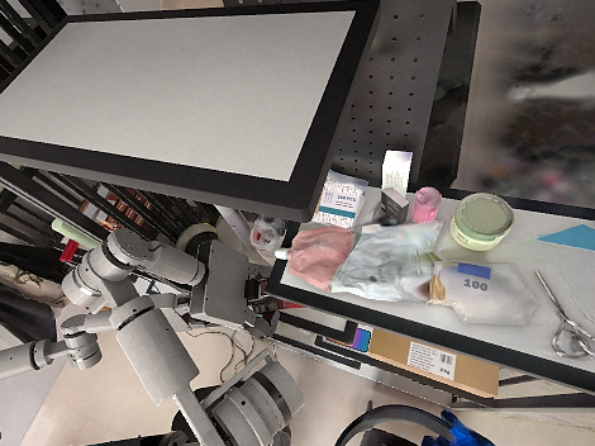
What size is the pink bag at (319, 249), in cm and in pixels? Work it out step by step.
Real size ≈ 12.3 cm
Edge pixels: (304, 281), (331, 225)
Apparent size = √((331 − 304)² + (281 − 225)²) = 62 px
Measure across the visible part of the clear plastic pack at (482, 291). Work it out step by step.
Real size ≈ 9.5 cm
Edge pixels: (481, 322), (483, 262)
Apparent size = √((483 − 481)² + (322 − 262)²) = 60 px
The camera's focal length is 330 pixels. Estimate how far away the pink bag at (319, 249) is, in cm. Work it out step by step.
Depth = focal length × real size ÷ apparent size = 330 × 12.3 ÷ 62 = 65.5 cm
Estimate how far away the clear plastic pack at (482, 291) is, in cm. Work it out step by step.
Depth = focal length × real size ÷ apparent size = 330 × 9.5 ÷ 60 = 52.2 cm
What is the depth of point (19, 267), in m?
1.365
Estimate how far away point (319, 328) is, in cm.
88.1
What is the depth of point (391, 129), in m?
0.568
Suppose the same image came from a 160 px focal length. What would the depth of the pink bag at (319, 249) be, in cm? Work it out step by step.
Depth = focal length × real size ÷ apparent size = 160 × 12.3 ÷ 62 = 31.7 cm
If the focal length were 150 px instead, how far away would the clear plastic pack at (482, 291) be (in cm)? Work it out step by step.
Depth = focal length × real size ÷ apparent size = 150 × 9.5 ÷ 60 = 23.8 cm
